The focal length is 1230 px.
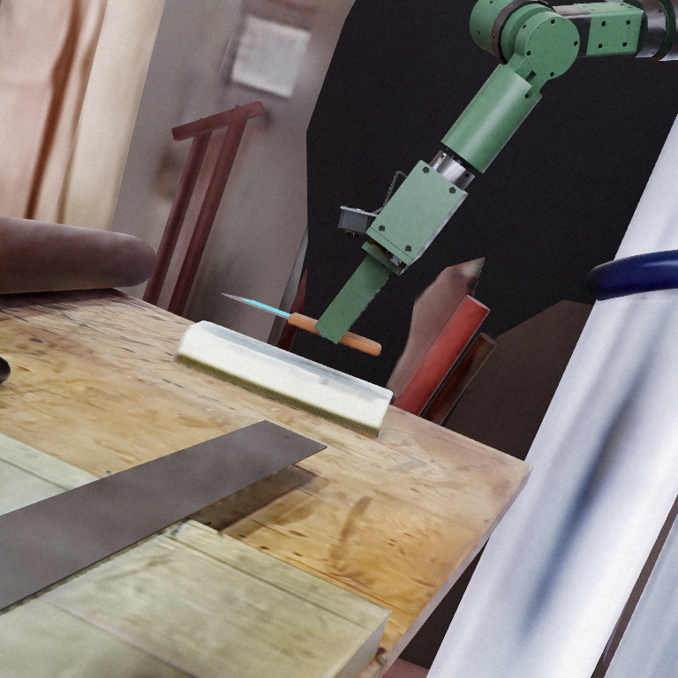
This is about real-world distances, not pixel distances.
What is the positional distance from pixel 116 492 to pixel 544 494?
1.294 metres

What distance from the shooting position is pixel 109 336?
102.8 cm

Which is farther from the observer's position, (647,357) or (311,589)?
(647,357)

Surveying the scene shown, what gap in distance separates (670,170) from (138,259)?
958 millimetres

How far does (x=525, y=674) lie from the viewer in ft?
5.836

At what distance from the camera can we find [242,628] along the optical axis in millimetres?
504

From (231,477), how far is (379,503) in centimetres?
17.3

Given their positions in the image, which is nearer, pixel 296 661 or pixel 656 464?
pixel 296 661

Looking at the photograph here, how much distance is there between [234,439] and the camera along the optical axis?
2.532ft

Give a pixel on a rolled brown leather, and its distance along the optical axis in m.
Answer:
(117,263), 1.153 m

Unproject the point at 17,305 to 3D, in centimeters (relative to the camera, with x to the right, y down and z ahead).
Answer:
(-26.7, -2.8, 102.0)

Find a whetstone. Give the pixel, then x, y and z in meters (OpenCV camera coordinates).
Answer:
[335, 387], at (-0.003, 0.040, 1.010)

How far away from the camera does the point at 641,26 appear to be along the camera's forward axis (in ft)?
3.409

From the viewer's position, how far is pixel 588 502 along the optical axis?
1781 millimetres

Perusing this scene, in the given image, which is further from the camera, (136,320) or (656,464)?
(656,464)

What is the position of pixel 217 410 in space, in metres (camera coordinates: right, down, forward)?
(-0.091, 0.054, 0.921)

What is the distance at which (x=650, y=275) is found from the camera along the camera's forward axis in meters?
1.742

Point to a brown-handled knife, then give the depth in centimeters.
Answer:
(309, 322), 102.8 centimeters

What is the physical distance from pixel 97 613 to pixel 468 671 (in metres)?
1.429

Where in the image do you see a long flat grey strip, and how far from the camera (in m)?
(148, 493), 0.616 m

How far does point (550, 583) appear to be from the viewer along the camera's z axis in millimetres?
1782
